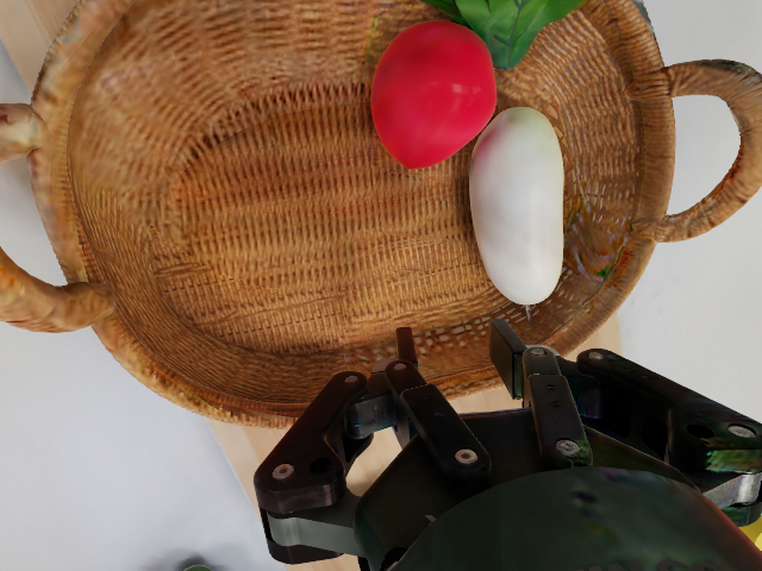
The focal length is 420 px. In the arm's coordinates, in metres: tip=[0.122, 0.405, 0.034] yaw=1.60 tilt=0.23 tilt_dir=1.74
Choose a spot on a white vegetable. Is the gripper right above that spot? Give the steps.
White vegetable: at (525, 199)
Spot straight below the gripper: (389, 284)
Gap right in the image: about 0.077 m
Gap up in the image: about 0.058 m
Image right, in the arm's axes = (cos(yaw), sin(yaw)) = (cos(1.60), sin(1.60)) = (-0.029, 1.000)
Image up, in the arm's axes = (-sin(yaw), cos(yaw)) = (-1.000, -0.029)
Move = gap right * image right + gap up * image up = 0.077 * (-0.029, 1.000) + 0.058 * (-1.000, -0.029) = (-0.060, 0.075) m
New position = tip + move = (0.122, 0.405) + (-0.060, 0.075) = (0.062, 0.480) m
Length of the move = sqrt((-0.060)^2 + 0.075^2) = 0.096 m
Lined up (within 0.02 m)? 0.096 >= 0.02, so no
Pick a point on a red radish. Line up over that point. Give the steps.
Red radish: at (408, 105)
Spot straight below the gripper: (389, 284)
Gap right in the image: about 0.006 m
Gap up in the image: about 0.117 m
Image right, in the arm's axes = (cos(yaw), sin(yaw)) = (cos(1.60), sin(1.60)) = (-0.029, 1.000)
Image up, in the arm's axes = (-sin(yaw), cos(yaw)) = (-1.000, -0.029)
Move = gap right * image right + gap up * image up = 0.006 * (-0.029, 1.000) + 0.117 * (-1.000, -0.029) = (-0.117, 0.003) m
New position = tip + move = (0.122, 0.405) + (-0.117, 0.003) = (0.005, 0.408) m
Length of the move = sqrt((-0.117)^2 + 0.003^2) = 0.117 m
Lined up before the move (within 0.02 m)? 0.117 >= 0.02, so no
